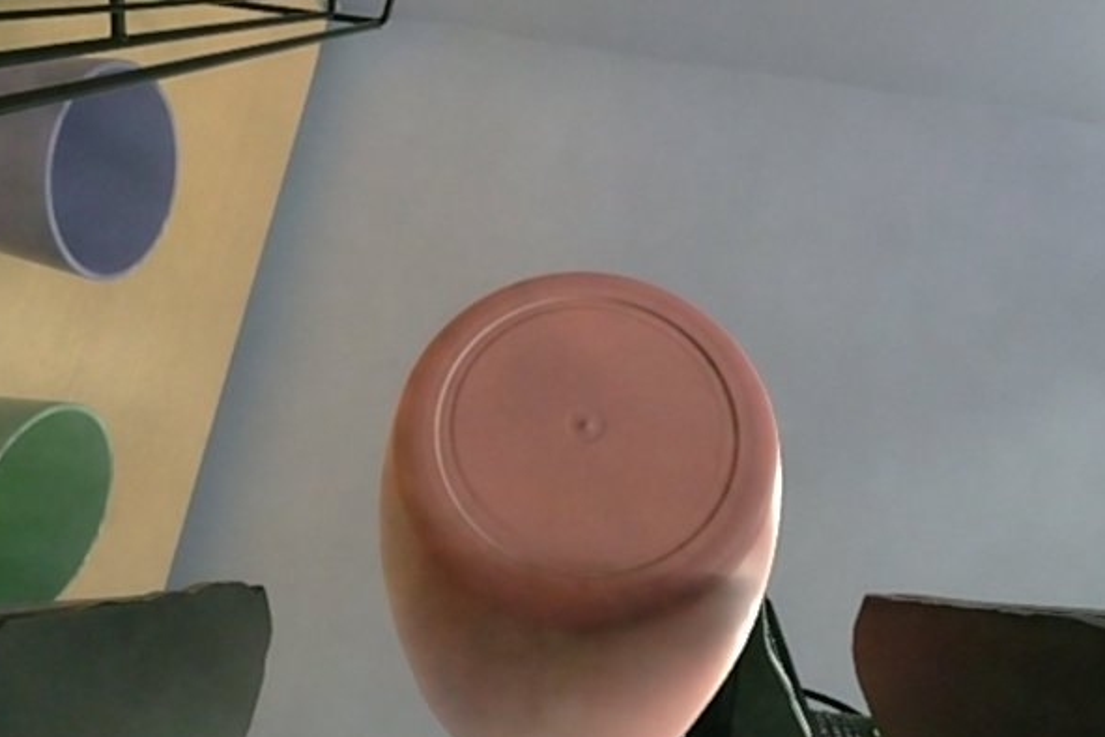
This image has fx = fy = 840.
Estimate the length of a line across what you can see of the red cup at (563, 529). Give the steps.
True span: about 5.5 cm
Opposite edges: (379, 529), (777, 529)
Span in pixels = 777 - 379 = 398 px
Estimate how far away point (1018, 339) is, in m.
0.791
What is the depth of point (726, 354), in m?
0.121
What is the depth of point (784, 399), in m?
0.785
